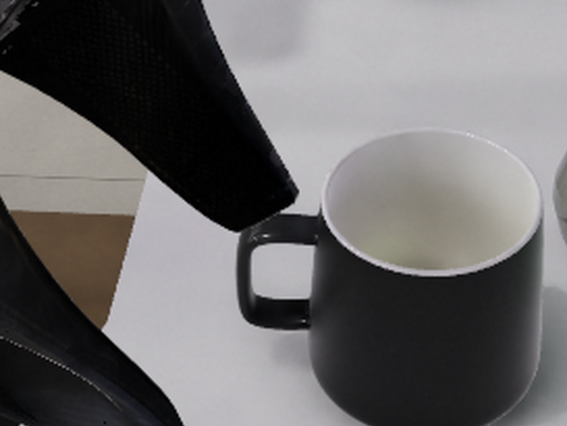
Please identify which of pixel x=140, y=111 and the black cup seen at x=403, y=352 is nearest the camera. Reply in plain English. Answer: The nearer one is pixel x=140, y=111.
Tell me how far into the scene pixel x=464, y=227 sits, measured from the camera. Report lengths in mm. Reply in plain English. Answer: Roughly 607 mm.
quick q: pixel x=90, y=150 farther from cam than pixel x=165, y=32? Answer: Yes.
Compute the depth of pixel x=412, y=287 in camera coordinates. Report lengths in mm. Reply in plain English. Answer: Around 519 mm.
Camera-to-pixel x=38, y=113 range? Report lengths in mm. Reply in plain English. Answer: Looks like 1864 mm.
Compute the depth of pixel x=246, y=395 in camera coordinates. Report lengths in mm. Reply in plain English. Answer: The camera is 593 mm from pixel x=246, y=395.
